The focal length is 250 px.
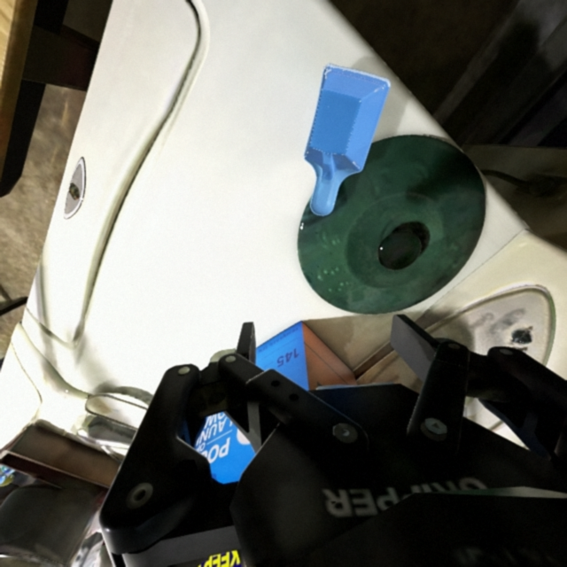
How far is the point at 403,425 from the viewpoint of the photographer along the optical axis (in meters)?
0.076

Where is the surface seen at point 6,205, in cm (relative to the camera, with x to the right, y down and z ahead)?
(-131.7, -36.9, 119.7)

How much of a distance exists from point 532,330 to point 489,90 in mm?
1158

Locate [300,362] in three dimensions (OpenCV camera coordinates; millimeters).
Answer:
(23, 106, 336)

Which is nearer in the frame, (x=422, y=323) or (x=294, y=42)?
(x=294, y=42)

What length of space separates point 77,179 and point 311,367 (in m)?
0.406

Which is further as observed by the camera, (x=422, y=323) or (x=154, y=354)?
(x=154, y=354)

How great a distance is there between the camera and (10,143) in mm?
470

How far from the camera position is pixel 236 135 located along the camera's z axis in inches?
10.74

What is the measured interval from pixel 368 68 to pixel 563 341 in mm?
376

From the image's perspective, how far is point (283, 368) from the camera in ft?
1.144

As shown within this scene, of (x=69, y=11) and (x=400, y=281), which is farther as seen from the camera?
(x=69, y=11)

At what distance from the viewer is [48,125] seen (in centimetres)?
104.1

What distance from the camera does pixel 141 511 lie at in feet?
0.179

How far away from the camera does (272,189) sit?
0.302m

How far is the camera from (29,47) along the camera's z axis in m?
0.397

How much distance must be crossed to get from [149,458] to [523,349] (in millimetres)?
422
